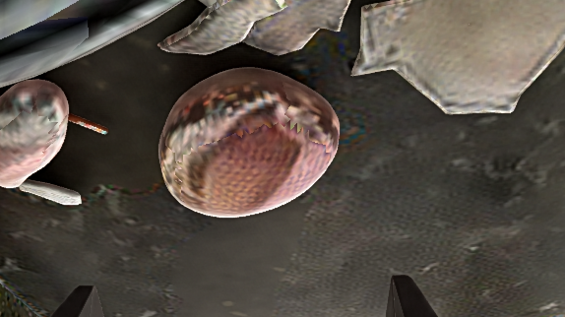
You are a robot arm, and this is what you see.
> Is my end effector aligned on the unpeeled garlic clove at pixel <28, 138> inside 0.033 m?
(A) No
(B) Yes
A
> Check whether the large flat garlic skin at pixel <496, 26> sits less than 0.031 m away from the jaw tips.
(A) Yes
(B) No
B
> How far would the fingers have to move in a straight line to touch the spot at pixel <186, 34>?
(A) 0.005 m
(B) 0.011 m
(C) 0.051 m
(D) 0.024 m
C
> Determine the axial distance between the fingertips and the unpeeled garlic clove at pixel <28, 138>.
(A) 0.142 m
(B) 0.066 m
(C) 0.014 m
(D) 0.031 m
D
